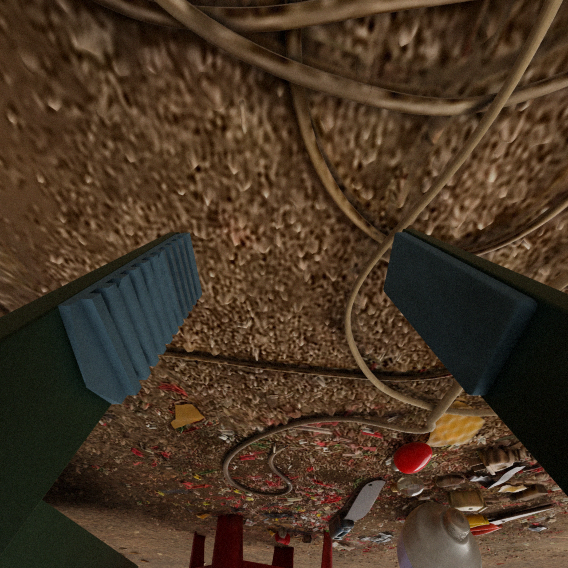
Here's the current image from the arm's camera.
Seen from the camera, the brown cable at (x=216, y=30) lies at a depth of 68 millimeters.
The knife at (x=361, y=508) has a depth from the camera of 362 millimeters.
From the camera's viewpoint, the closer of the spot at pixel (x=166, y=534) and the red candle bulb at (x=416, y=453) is the red candle bulb at (x=416, y=453).
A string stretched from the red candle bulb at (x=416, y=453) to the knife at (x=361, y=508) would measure 228 millimeters.
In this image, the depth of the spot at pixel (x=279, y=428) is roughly 235 millimeters.
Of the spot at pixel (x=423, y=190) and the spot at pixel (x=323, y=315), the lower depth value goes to the spot at pixel (x=423, y=190).
